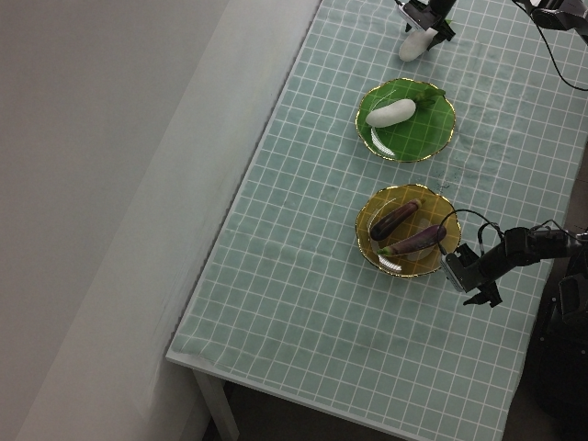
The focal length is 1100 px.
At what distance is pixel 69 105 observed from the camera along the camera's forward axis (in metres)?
1.724

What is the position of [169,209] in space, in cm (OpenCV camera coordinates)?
(-26.1, -2.2, 231.5)

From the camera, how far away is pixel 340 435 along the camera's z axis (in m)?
3.185

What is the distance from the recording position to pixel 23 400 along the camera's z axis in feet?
6.146

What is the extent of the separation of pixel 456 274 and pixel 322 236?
1.641 ft

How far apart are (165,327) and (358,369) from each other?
450 mm

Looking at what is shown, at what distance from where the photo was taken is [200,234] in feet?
8.448

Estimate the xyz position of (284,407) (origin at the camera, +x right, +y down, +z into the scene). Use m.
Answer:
(-0.028, 0.549, 3.237)

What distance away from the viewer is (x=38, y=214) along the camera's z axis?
1727 mm

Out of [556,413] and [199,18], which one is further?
[556,413]

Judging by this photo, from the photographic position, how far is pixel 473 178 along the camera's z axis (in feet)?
8.844

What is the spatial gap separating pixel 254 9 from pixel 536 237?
82.7 centimetres

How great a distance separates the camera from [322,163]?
2745mm

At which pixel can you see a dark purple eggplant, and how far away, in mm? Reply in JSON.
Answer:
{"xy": [387, 225], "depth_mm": 2601}

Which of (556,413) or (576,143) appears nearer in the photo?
(576,143)

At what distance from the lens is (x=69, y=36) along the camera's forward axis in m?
1.659

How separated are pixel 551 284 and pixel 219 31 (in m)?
1.538
